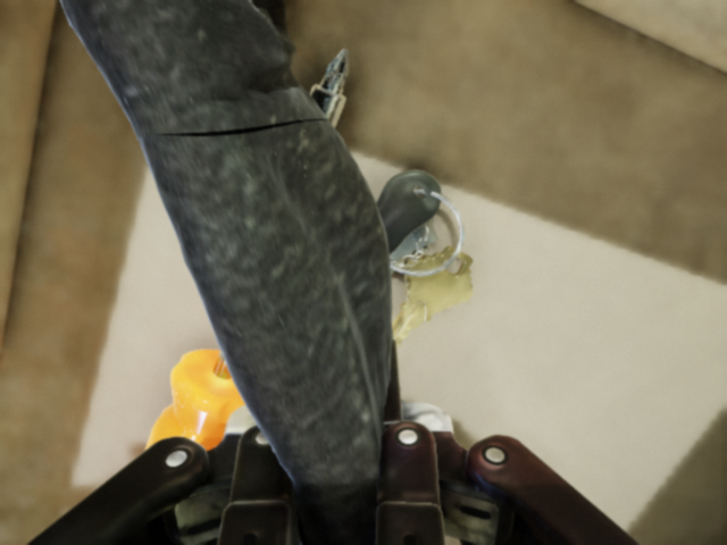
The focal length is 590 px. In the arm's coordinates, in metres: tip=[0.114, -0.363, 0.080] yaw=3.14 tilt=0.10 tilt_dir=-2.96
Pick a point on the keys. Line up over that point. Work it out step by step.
Keys: at (407, 233)
Going straight down, the gripper lands at: (338, 315)
Error right in the picture ≈ 0.021 m
Error up in the picture ≈ 0.034 m
Picture right, in the arm's axes = (cos(yaw), sin(yaw)) = (cos(3.14), sin(3.14)) = (-1.000, 0.002)
Picture up, in the arm's axes = (-sin(yaw), cos(yaw)) = (-0.002, -1.000)
Move = error right · picture right + error up · picture up = 0.021 · (-1.000, 0.002) + 0.034 · (-0.002, -1.000) = (-0.021, -0.034) m
New position = tip + move = (0.114, -0.363) + (-0.021, -0.034) = (0.093, -0.397) m
Length of the move = √((-0.021)² + (-0.034)²) = 0.040 m
Lined up before the move (within 0.02 m)? 0.040 ≥ 0.02, so no
